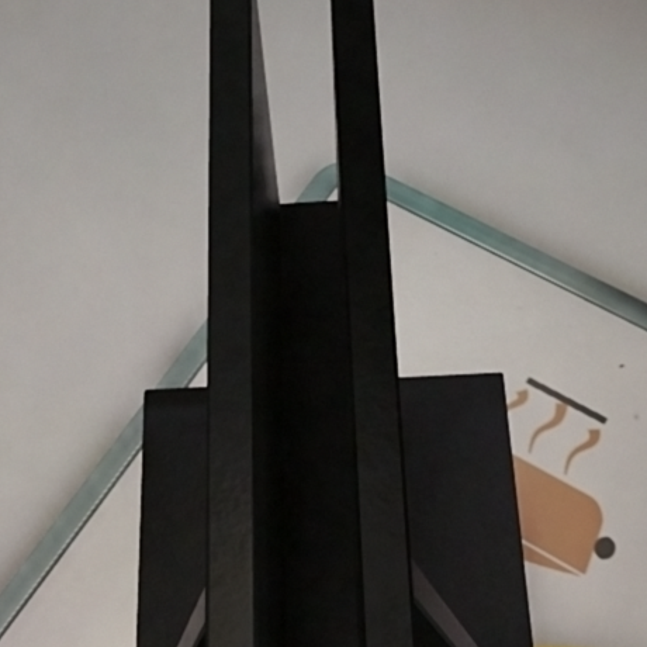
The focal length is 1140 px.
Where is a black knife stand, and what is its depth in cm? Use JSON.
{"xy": [277, 514], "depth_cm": 14.5}
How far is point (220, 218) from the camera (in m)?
0.124
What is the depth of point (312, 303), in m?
0.178
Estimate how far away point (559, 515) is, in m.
0.320
